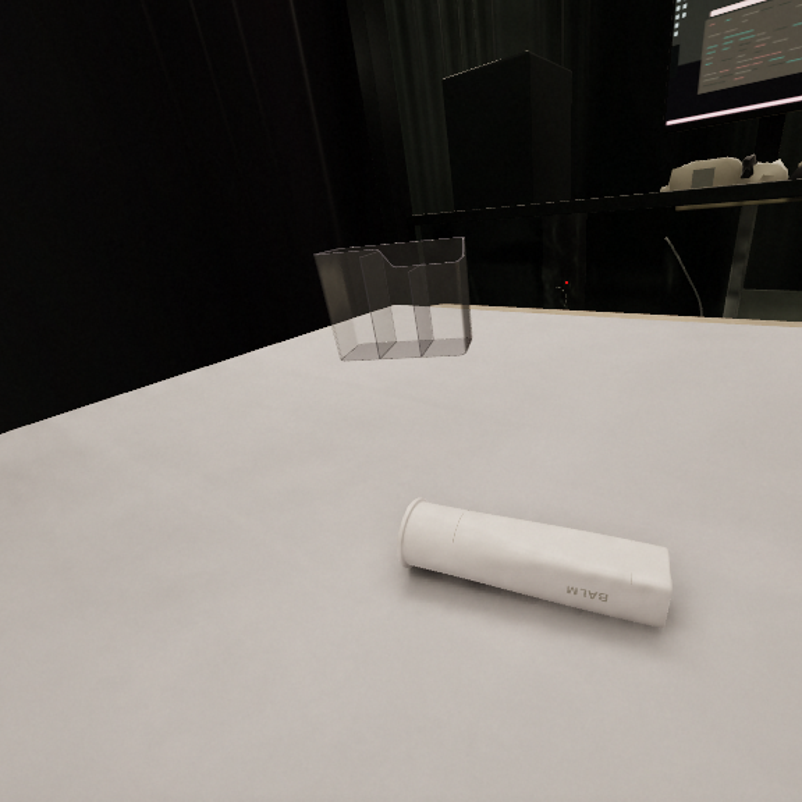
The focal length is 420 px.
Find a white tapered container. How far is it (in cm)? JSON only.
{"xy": [483, 559], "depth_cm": 13.7}
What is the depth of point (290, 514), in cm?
19.6
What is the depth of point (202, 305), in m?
1.15
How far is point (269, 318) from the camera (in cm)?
131.5
